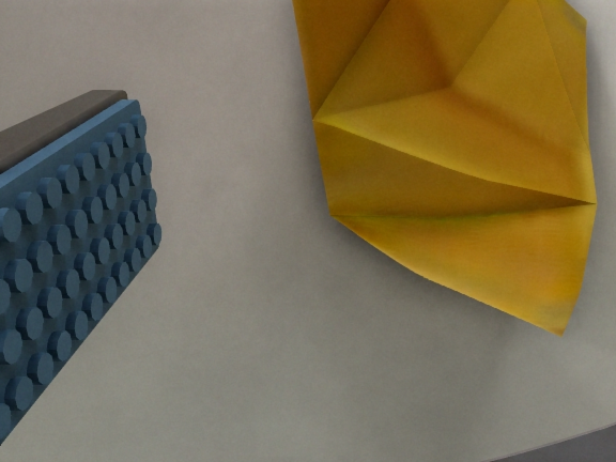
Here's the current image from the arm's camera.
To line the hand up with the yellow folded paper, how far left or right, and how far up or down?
0.0 inches right; 0.4 inches down
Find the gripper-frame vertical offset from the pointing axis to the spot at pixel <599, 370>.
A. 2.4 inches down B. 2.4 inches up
A
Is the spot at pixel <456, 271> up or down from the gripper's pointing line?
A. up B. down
B
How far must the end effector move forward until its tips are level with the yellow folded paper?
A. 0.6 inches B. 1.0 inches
A
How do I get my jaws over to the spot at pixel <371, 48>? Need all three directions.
0.6 inches left; 0.4 inches up; 1.3 inches forward
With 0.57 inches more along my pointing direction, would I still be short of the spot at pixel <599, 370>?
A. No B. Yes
B
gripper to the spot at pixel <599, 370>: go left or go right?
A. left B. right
B
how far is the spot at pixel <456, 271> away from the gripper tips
1.0 inches
